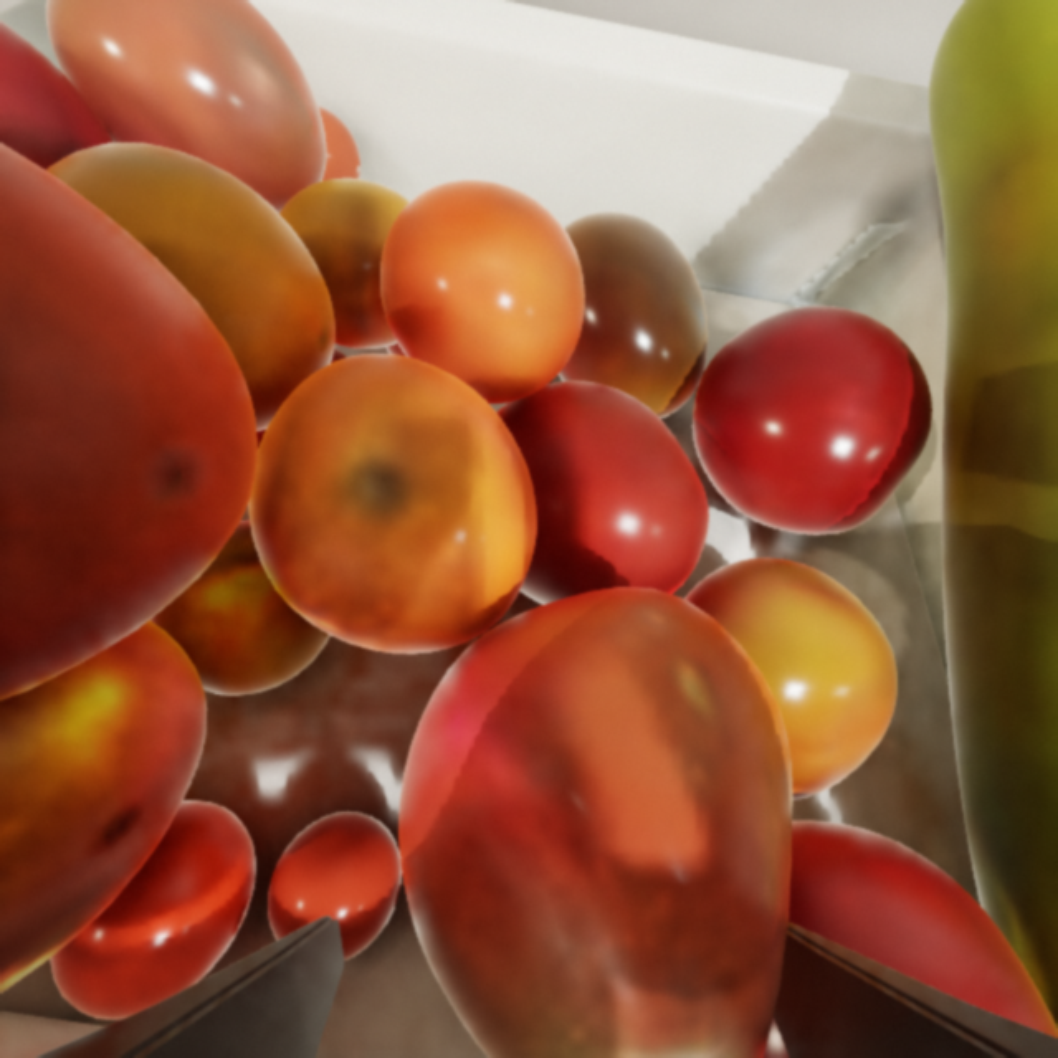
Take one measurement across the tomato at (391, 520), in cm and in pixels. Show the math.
True size: about 5.8 cm
Endpoints: (368, 649), (421, 360)
Apparent size = sqrt((421 - 368)^2 + (649 - 360)^2) = 294 px
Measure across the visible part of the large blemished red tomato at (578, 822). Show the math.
True size: about 6.1 cm
Endpoints: (398, 822), (791, 822)
Apparent size = 791 - 398 = 393 px
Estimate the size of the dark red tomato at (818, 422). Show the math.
True size: about 7.5 cm
Endpoints: (720, 349), (900, 484)
Apparent size = sqrt((900 - 720)^2 + (484 - 349)^2) = 225 px
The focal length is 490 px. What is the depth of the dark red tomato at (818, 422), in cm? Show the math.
Distance from the camera = focal length * true size / apparent size = 490 * 7.5 / 225 = 16.3 cm
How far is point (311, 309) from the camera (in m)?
0.110
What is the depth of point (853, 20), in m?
0.249
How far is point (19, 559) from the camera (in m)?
0.045
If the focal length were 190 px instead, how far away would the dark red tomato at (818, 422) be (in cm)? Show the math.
Distance from the camera = focal length * true size / apparent size = 190 * 7.5 / 225 = 6.3 cm
